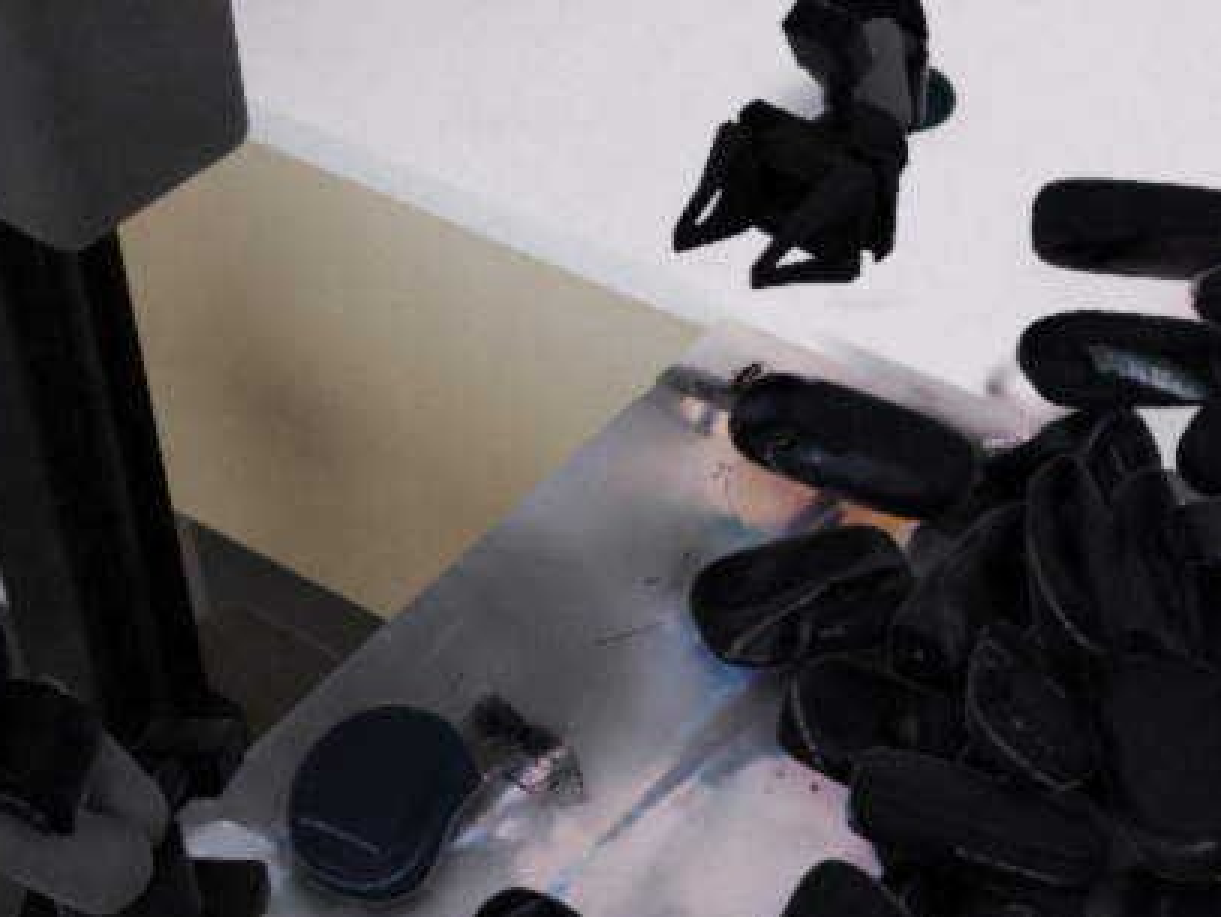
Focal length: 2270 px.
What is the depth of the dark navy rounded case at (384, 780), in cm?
123.3
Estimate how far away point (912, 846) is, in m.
1.119
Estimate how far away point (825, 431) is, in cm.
137.8
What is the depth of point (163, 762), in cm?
101.6
